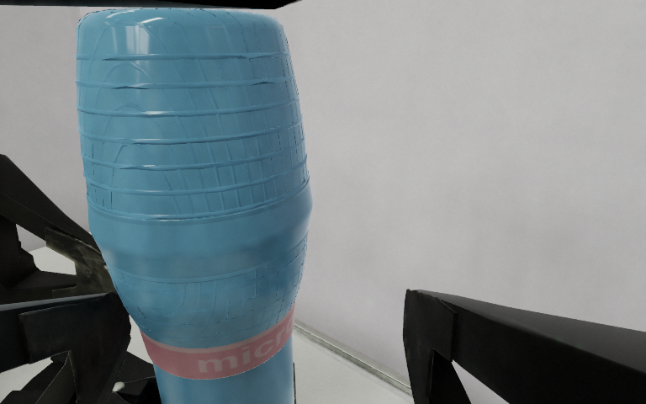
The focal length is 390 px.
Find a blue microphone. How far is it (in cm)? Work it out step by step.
Pixel: (235, 249)
Edges: (88, 219), (311, 194)
Span in the image = sqrt((311 - 88)**2 + (219 - 194)**2) = 224 px
Real span ~ 4.1 cm
Distance from the camera = focal length * real span / span in the image = 390 * 4.1 / 224 = 7.1 cm
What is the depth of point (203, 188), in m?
0.064
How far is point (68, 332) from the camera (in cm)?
7.9
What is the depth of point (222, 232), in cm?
6.6
